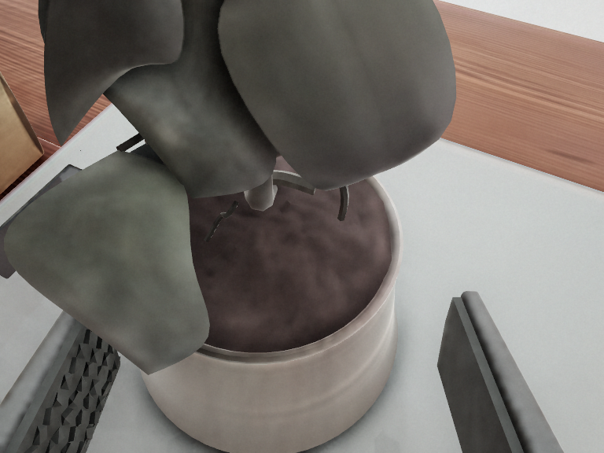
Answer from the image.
Which is the more faraway one, the surface at [392, 349] or the potted plant at pixel [289, 244]?
[A] the potted plant at pixel [289, 244]
[B] the surface at [392, 349]
Answer: B
Taking depth into account, what's the distance between the surface at [135, 296] and the potted plant at pixel [289, 244]?
[A] 0.060 m
[B] 0.099 m
Answer: A
Where along the depth axis is the surface at [167, 293], counting from the camera?
[A] 0.079 m
[B] 0.036 m
Answer: A
what depth is the surface at [137, 310] at
[A] 0.080 m
[B] 0.054 m
Answer: A
When you look at this picture and think about how far things are from the camera, which would you say is nearer, the surface at [275, 266] or the surface at [135, 296]?
[A] the surface at [275, 266]
[B] the surface at [135, 296]
Answer: B
is the camera less than 0.084 m away from the surface at [381, 311]
[A] Yes
[B] No
Answer: B
Say the depth of the surface at [83, 316].
[A] 0.082 m
[B] 0.039 m
[C] 0.176 m
[D] 0.018 m
Answer: A
